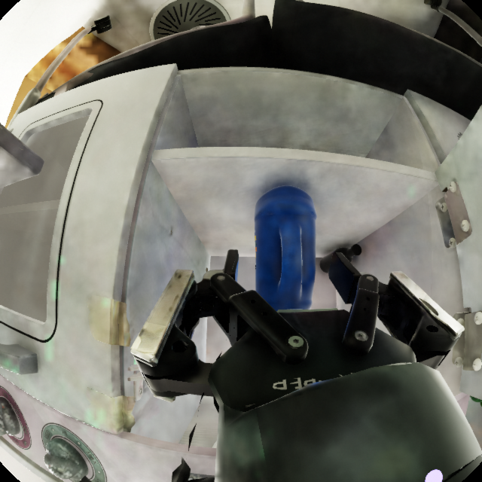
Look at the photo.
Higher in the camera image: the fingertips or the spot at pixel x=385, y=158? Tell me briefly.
The spot at pixel x=385, y=158 is higher in the camera image.
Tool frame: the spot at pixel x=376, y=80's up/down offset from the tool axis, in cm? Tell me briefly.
That's 18.9 centimetres up, gripper frame.
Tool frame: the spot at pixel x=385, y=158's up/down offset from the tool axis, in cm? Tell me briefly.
That's 8.5 centimetres up, gripper frame.
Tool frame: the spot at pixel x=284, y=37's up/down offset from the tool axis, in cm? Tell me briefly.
That's 23.0 centimetres up, gripper frame.
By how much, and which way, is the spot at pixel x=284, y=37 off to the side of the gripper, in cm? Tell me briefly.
Approximately 1.6 centimetres right.
